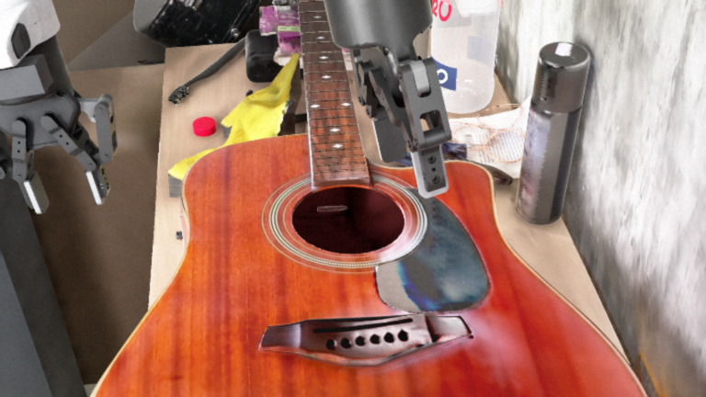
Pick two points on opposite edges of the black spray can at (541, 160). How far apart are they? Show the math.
Real span ≈ 5.0 cm
Edge pixels: (522, 158), (570, 165)
Apparent span = √((570 − 522)² + (165 − 158)²) = 49 px
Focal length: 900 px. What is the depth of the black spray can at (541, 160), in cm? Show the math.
Depth = focal length × real span / apparent span = 900 × 5.0 / 49 = 91.8 cm
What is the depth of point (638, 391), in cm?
64.8
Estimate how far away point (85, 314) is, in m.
1.822
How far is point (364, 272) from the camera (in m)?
0.752
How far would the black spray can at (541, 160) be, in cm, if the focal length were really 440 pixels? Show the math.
Depth = focal length × real span / apparent span = 440 × 5.0 / 49 = 44.9 cm
